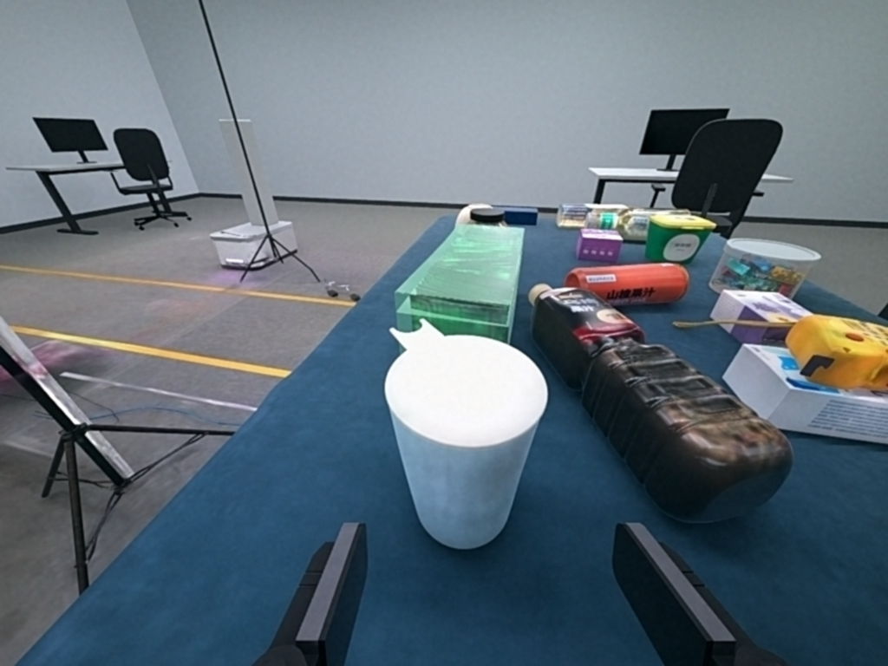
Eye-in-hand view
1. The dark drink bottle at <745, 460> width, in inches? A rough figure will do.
3 inches or so.
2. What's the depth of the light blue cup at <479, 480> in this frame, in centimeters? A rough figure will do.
I'd say 14 centimeters.
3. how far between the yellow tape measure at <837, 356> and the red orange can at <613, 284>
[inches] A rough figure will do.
It's about 8 inches.
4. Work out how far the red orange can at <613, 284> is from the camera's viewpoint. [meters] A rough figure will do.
About 0.41 meters from the camera.
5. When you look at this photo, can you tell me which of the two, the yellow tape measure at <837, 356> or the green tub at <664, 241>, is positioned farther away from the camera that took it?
The green tub is the farther one.
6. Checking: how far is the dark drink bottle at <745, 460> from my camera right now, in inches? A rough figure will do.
Looks like 6 inches.
